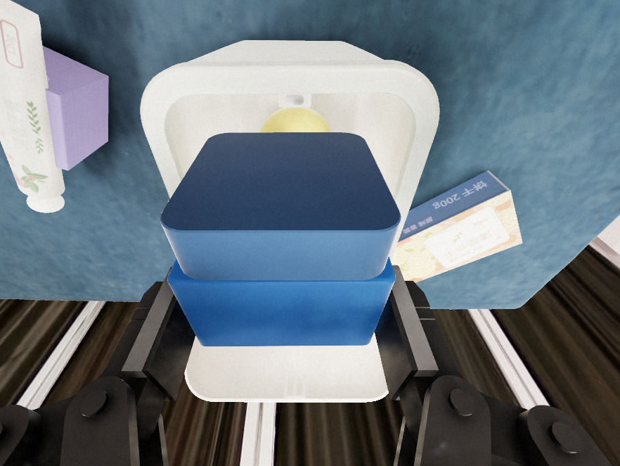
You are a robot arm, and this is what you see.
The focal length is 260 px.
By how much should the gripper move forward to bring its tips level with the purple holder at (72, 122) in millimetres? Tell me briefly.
178 mm or so.
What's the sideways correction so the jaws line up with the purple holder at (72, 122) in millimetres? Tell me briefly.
I'd say 192 mm left.
